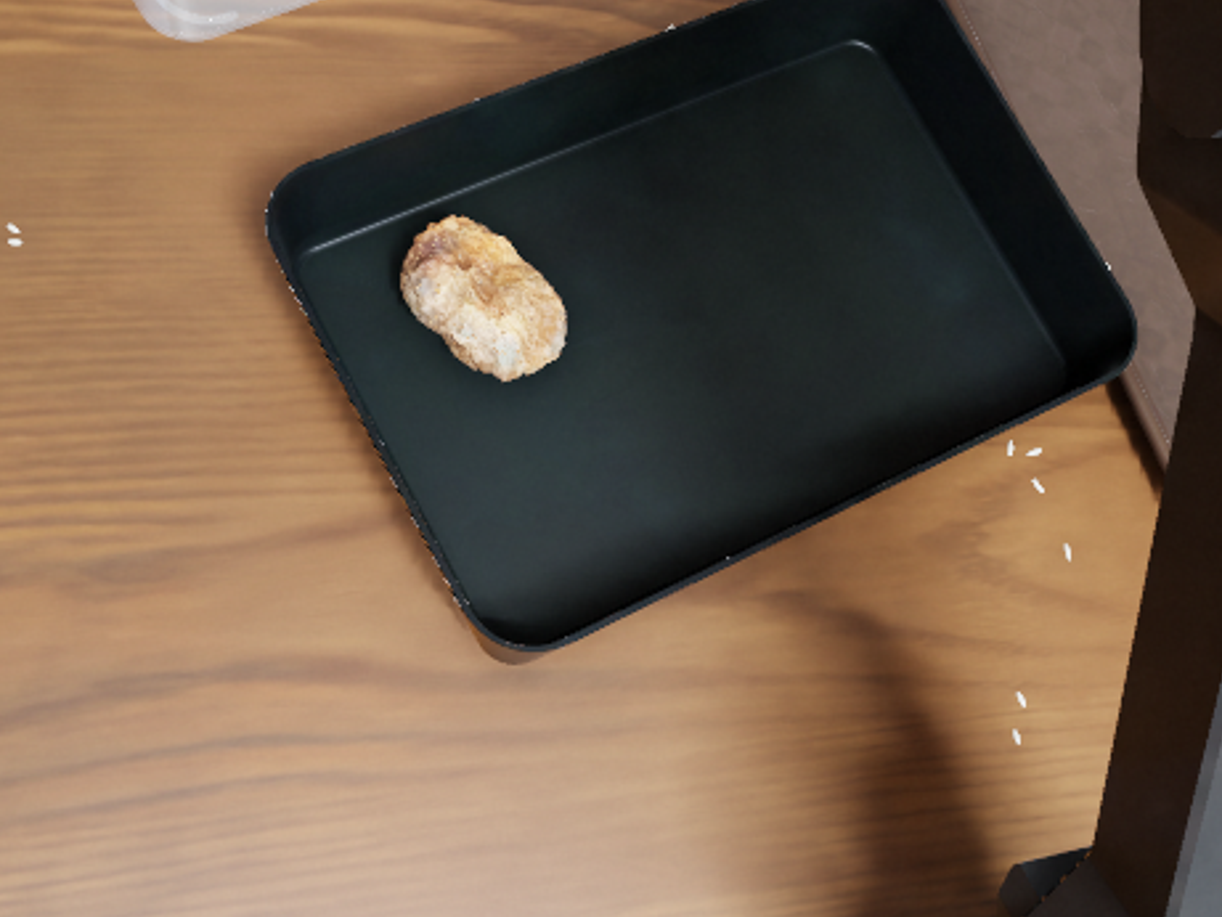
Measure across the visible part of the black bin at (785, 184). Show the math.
Actual size ≈ 26.9 cm
Edge pixels: (368, 437), (1017, 120)
Size in pixels = √((1017 − 368)² + (437 − 120)²) = 722 px
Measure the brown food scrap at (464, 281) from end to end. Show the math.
Actual size ≈ 6.1 cm
Edge pixels: (418, 235), (545, 362)
Size in pixels = √((545 − 418)² + (362 − 235)²) = 180 px
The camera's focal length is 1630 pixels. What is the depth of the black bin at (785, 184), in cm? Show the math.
Distance from the camera = focal length × actual size ÷ size in pixels = 1630 × 26.9 ÷ 722 = 60.7 cm
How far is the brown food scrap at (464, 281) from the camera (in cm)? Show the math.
Distance from the camera = focal length × actual size ÷ size in pixels = 1630 × 6.1 ÷ 180 = 55.2 cm
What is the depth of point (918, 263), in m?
0.629
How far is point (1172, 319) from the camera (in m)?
0.645
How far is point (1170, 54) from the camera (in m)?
0.269
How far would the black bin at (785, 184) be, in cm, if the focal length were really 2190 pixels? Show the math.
Distance from the camera = focal length × actual size ÷ size in pixels = 2190 × 26.9 ÷ 722 = 81.6 cm
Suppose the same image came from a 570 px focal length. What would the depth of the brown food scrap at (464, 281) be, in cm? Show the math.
Distance from the camera = focal length × actual size ÷ size in pixels = 570 × 6.1 ÷ 180 = 19.3 cm
